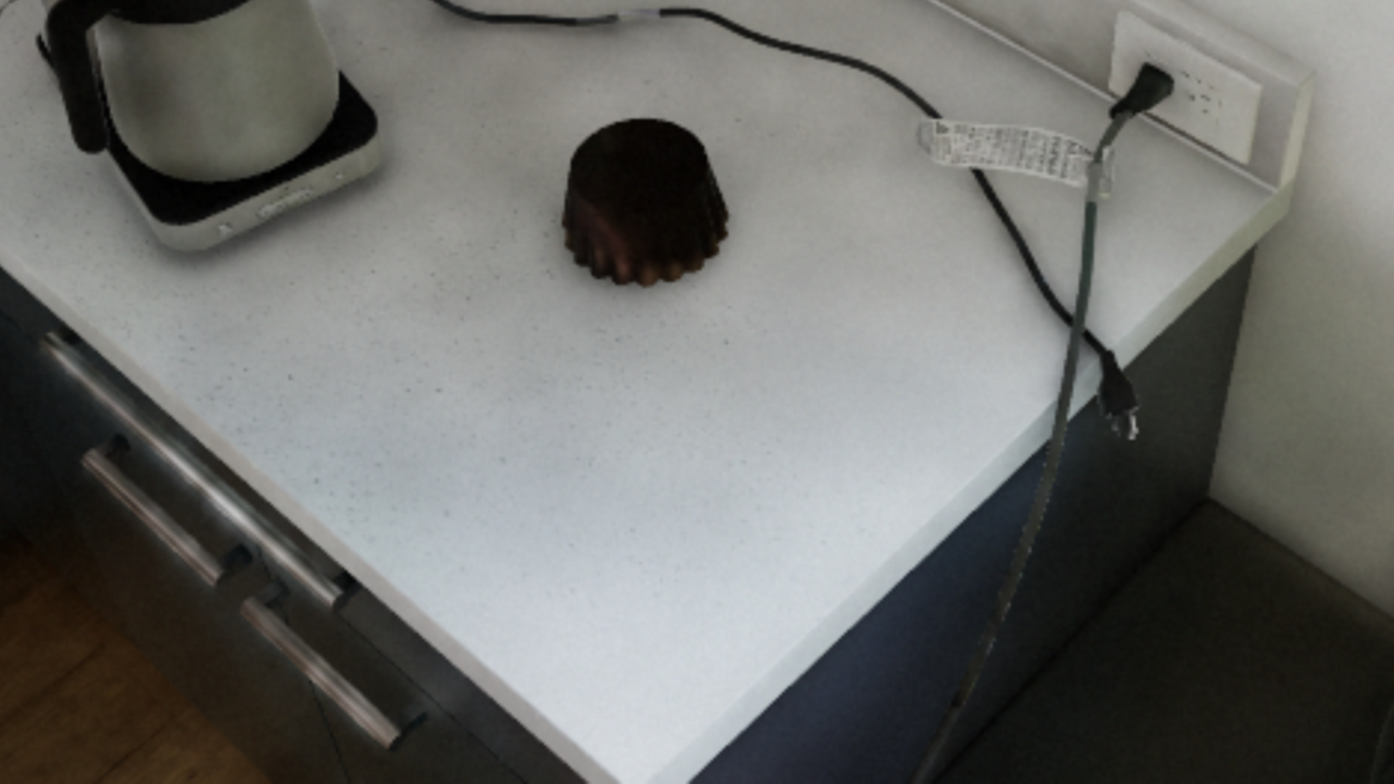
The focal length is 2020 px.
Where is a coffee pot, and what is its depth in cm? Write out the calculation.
Location: (206, 105)
Edges: (54, 69), (317, 19)
Size in pixels = √((317 − 54)² + (69 − 19)²) = 268 px
Actual size ≈ 17.8 cm
Depth = focal length × actual size / size in pixels = 2020 × 17.8 / 268 = 134.2 cm
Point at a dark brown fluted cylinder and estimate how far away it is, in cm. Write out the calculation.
Location: (646, 200)
Edges: (644, 118), (644, 288)
Size in pixels = 288 − 118 = 170 px
Actual size ≈ 12.1 cm
Depth = focal length × actual size / size in pixels = 2020 × 12.1 / 170 = 143.8 cm
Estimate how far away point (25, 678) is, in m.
2.242
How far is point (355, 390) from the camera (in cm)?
133.1
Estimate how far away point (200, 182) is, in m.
1.411
